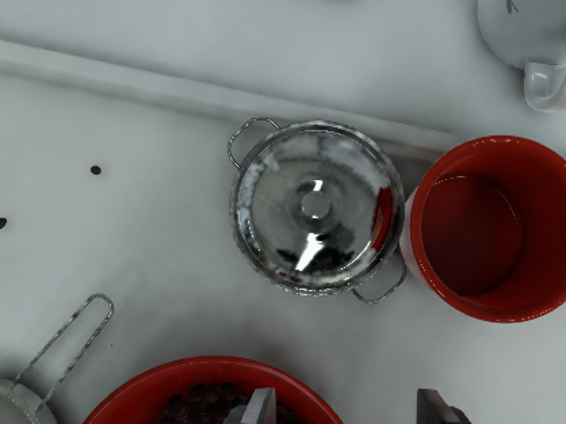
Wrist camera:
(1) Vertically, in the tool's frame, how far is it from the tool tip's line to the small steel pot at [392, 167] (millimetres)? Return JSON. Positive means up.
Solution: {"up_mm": 99}
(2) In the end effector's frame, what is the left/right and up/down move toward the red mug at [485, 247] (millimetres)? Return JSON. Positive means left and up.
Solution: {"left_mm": -91, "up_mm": 53}
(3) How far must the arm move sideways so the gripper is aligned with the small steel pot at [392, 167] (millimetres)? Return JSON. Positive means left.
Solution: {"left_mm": -29}
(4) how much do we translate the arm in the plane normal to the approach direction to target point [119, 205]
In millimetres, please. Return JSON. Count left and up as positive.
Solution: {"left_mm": 139, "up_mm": 79}
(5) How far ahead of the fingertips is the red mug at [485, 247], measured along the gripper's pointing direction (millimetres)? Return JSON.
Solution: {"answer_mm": 144}
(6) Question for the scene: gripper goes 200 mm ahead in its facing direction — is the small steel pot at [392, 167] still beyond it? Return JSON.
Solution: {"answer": false}
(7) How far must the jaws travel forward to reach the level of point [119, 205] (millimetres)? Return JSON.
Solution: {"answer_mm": 144}
